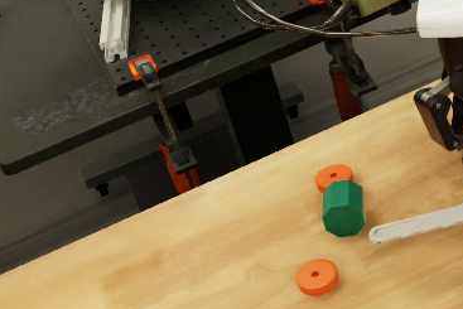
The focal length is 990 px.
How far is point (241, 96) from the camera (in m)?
1.192
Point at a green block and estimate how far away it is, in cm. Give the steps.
Position in the image: (337, 216)
Edge pixels: (343, 180), (343, 237)
Apparent span = 237 - 180 = 57 px
Actual span ≈ 5.2 cm
Depth = focal length × actual span / apparent span = 990 × 5.2 / 57 = 90.3 cm
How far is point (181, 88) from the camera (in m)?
1.111
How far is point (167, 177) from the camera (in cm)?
219.3
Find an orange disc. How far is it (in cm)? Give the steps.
Position in the image: (321, 274)
Edge pixels: (298, 283), (337, 270)
Apparent span = √((337 - 298)² + (283 - 270)²) = 41 px
Actual span ≈ 3.7 cm
Depth = focal length × actual span / apparent span = 990 × 3.7 / 41 = 89.3 cm
